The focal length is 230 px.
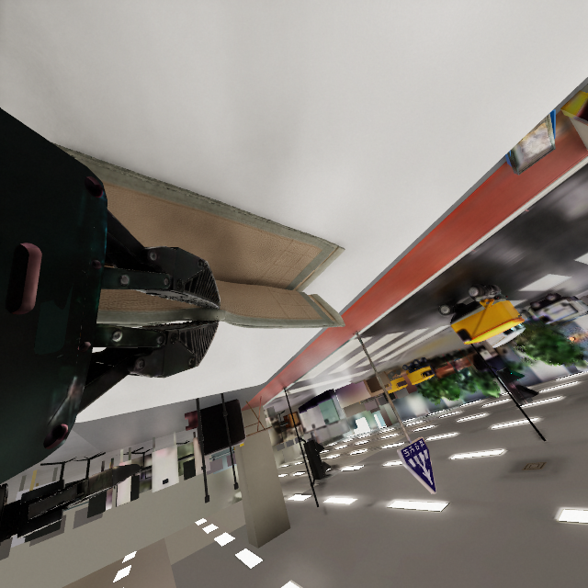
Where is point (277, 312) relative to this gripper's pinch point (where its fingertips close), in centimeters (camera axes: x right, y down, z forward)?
(5.0, 0.5, 7.8)

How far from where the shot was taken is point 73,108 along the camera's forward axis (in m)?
0.15

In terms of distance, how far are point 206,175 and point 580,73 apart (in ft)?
1.30

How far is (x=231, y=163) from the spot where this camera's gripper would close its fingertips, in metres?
0.14

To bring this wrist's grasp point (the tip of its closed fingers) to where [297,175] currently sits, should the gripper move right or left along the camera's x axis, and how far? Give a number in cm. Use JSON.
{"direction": "right", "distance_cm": 7.4}

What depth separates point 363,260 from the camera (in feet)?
1.35

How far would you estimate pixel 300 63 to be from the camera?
0.17 m

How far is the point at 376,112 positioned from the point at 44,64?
23.6 centimetres

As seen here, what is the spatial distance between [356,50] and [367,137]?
0.223 feet

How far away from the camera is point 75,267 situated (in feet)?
0.21

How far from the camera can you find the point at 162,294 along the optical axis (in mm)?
136

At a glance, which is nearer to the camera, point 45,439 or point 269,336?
point 45,439

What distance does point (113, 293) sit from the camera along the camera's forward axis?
190mm

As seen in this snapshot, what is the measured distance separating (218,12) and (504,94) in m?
0.28

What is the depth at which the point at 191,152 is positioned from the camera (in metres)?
0.19

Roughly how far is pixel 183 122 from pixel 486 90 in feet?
0.93

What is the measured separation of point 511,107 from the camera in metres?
0.25

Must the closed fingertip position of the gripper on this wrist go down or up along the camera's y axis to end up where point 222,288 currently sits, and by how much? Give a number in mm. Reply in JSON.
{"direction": "up", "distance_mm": 23}

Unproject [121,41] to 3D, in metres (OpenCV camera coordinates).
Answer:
(-0.101, -0.148, 0.135)

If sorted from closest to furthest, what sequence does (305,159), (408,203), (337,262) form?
(305,159) → (408,203) → (337,262)

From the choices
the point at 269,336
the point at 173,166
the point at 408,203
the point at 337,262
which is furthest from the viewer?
the point at 269,336

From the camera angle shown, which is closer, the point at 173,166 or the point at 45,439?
the point at 45,439

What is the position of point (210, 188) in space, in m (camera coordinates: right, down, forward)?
(-0.080, -0.102, 0.223)

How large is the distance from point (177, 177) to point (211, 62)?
0.09 meters

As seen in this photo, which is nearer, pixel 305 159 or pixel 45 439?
pixel 45 439

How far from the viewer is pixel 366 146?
23.5 cm

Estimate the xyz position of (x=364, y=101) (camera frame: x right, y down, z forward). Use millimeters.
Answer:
(61, -167, 200)
